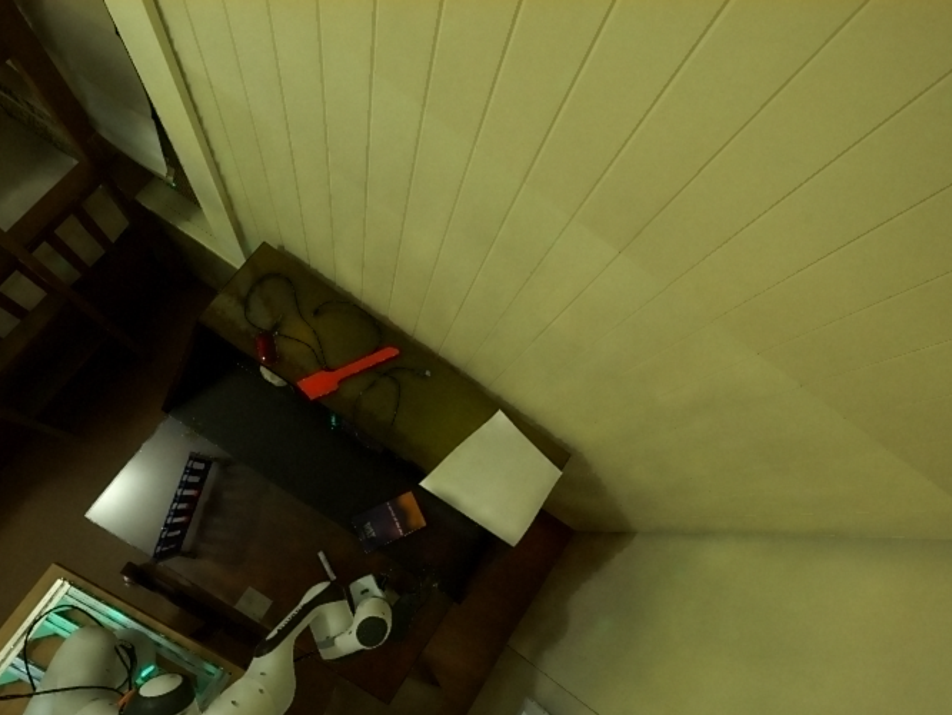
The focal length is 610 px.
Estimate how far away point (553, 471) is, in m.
1.663
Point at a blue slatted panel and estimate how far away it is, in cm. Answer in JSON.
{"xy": [170, 554], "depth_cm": 152.1}
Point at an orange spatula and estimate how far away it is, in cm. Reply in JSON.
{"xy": [323, 379], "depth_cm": 155.1}
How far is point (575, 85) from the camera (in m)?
0.655
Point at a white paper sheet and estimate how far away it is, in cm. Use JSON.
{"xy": [495, 454], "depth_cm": 163.5}
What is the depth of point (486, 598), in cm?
260.2
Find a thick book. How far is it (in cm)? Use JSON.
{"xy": [393, 526], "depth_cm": 175.6}
